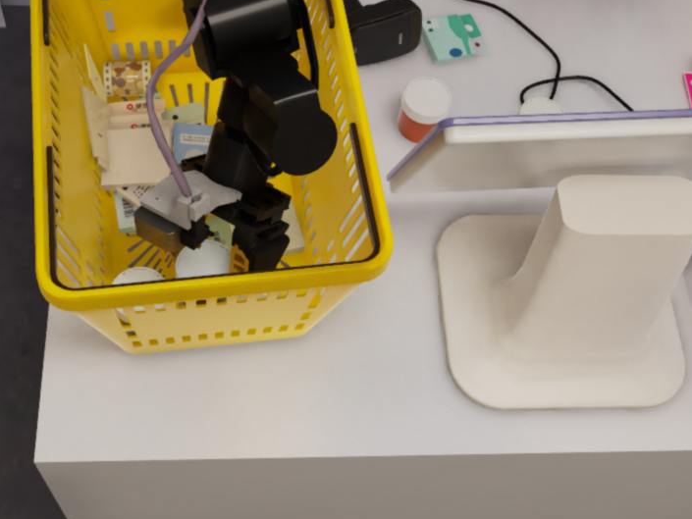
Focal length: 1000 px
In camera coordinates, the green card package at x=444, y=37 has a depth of 120 cm.
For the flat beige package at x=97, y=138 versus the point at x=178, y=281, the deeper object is the flat beige package at x=97, y=138.
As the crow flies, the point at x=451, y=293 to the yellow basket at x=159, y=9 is 43 cm.
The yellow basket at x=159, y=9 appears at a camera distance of 106 cm.
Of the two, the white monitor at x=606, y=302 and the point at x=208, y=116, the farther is the point at x=208, y=116.
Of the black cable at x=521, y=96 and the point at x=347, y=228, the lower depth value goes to the point at x=347, y=228.
